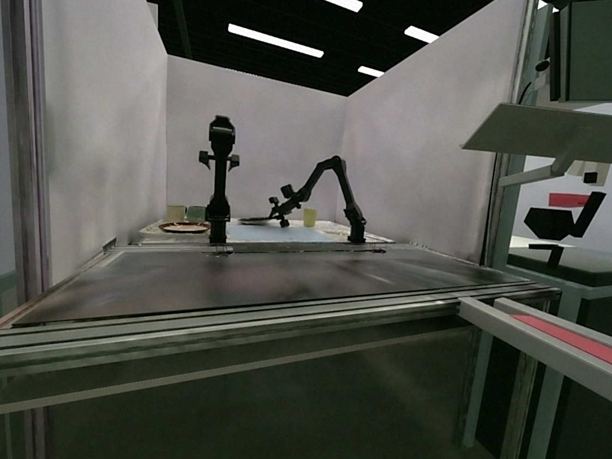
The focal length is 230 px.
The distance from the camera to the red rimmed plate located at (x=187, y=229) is 0.978 meters.
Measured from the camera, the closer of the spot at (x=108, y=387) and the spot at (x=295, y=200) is the spot at (x=108, y=387).
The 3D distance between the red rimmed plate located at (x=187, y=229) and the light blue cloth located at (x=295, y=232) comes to 0.513 meters.
